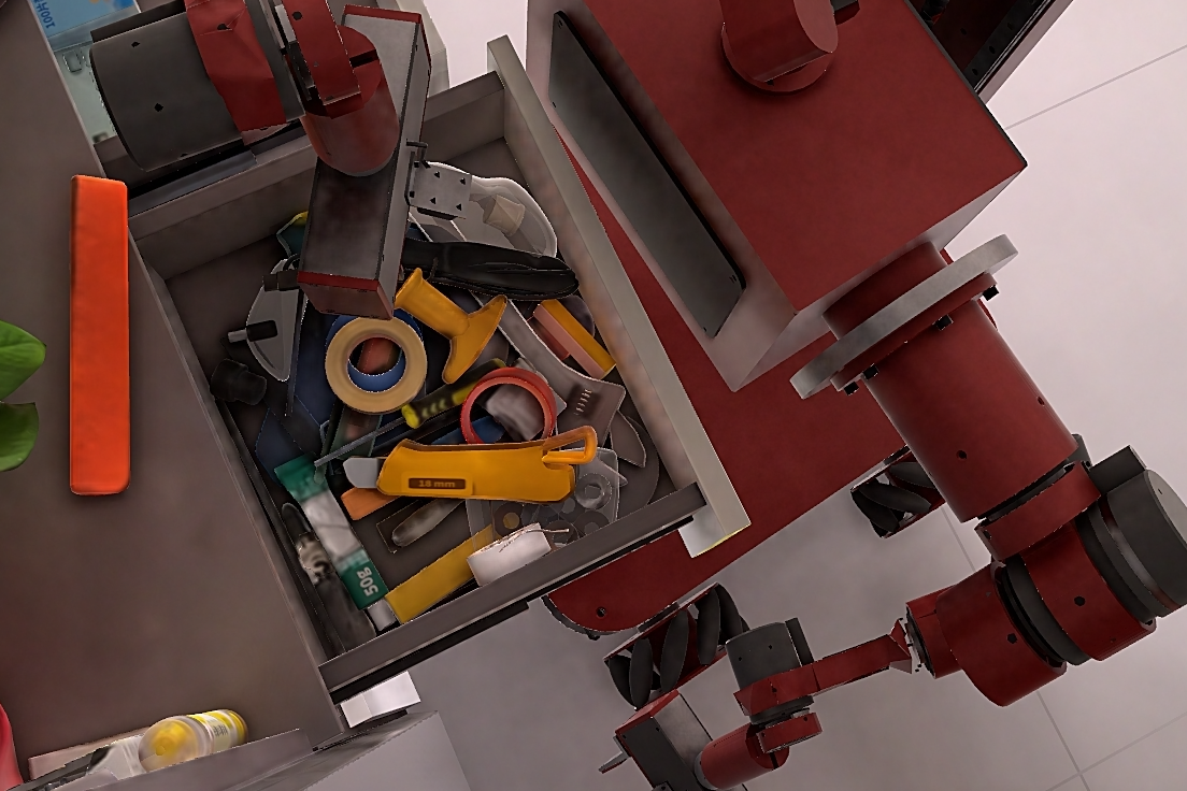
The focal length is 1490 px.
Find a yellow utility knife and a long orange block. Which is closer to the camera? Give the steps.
Yellow utility knife: at (533, 466), depth ≈ 107.3 cm
Long orange block: at (93, 452), depth ≈ 93.9 cm
Depths: 93.9 < 107.3
Answer: long orange block
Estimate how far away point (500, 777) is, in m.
1.86
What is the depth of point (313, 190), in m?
0.80
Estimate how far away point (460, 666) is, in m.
1.89
